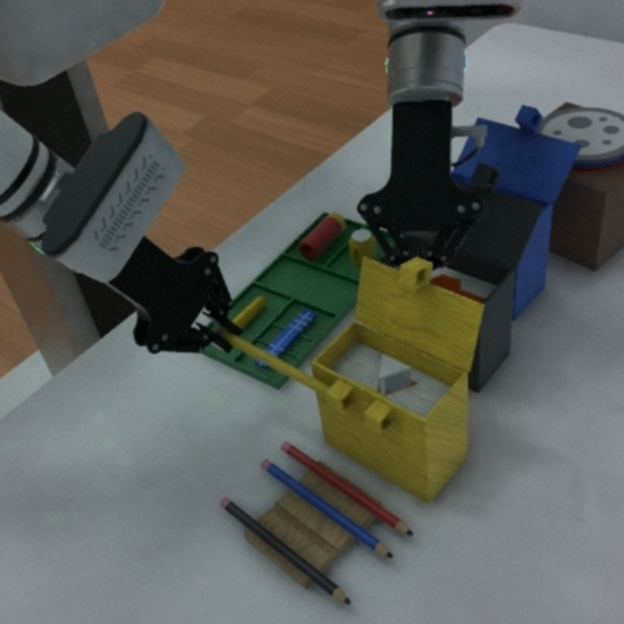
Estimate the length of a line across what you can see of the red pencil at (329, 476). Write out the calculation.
Physical span ≈ 12.9 cm
Opposite edges: (282, 443), (413, 535)
Span in pixels = sqrt((413 - 282)^2 + (535 - 443)^2) = 160 px
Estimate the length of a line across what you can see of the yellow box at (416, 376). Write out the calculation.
Physical span ≈ 10.8 cm
Opposite edges: (336, 336), (467, 402)
Span in pixels = sqrt((467 - 336)^2 + (402 - 336)^2) = 147 px
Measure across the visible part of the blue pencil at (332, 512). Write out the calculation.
Physical span ≈ 12.7 cm
Opposite edges: (262, 462), (392, 556)
Span in pixels = sqrt((392 - 262)^2 + (556 - 462)^2) = 160 px
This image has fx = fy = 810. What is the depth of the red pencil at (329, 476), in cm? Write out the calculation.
Distance = focal length * physical span / span in pixels = 810 * 12.9 / 160 = 65.3 cm
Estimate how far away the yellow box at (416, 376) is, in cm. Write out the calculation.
Distance = focal length * physical span / span in pixels = 810 * 10.8 / 147 = 59.5 cm
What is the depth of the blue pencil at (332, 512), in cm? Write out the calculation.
Distance = focal length * physical span / span in pixels = 810 * 12.7 / 160 = 64.3 cm
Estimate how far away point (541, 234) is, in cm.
70.3
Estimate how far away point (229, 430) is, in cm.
69.9
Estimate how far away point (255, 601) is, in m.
0.58
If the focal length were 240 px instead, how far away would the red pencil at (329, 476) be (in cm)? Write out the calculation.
Distance = focal length * physical span / span in pixels = 240 * 12.9 / 160 = 19.4 cm
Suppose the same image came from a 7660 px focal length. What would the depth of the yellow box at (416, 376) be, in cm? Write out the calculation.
Distance = focal length * physical span / span in pixels = 7660 * 10.8 / 147 = 562.8 cm
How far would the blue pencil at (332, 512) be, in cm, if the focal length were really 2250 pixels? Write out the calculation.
Distance = focal length * physical span / span in pixels = 2250 * 12.7 / 160 = 178.6 cm
